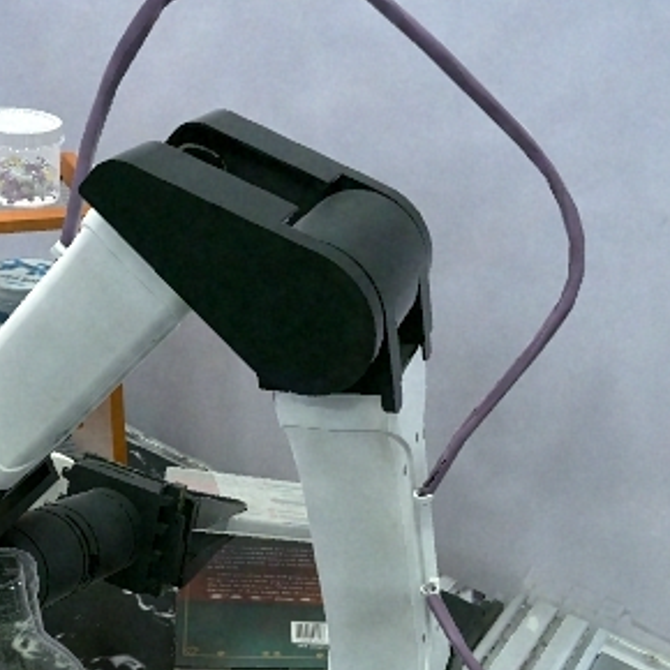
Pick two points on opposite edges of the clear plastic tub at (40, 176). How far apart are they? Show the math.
Actual size ≈ 4.1 cm
Opposite edges: (17, 207), (19, 150)
Apparent size = √((19 − 17)² + (207 − 150)²) = 57 px
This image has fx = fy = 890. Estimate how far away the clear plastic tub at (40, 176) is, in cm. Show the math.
Depth = focal length × actual size / apparent size = 890 × 4.1 / 57 = 64.0 cm
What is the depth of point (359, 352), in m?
0.341
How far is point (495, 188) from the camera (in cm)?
63.1
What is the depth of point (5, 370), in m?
0.415
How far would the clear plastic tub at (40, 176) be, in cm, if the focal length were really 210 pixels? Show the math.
Depth = focal length × actual size / apparent size = 210 × 4.1 / 57 = 15.1 cm
